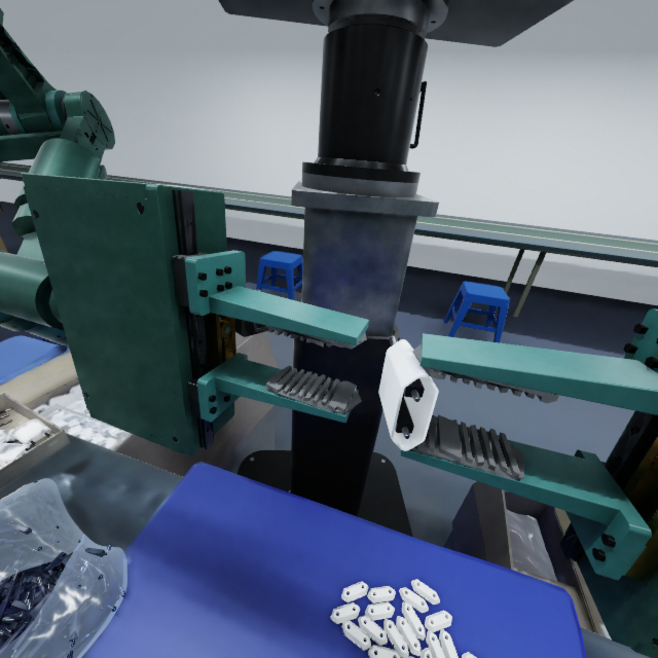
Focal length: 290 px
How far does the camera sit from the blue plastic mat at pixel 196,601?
Its depth is about 12 inches.

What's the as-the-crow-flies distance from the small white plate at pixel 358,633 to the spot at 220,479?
About 10 inches apart.

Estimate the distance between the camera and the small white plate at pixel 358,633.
12 inches, roughly.

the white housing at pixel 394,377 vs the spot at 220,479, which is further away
That would be the spot at 220,479.

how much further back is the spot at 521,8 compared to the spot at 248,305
Looks like 5 inches.

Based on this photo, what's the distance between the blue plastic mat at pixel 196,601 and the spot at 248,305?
My estimate is 15 inches.

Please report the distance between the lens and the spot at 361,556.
Looks like 14 inches.

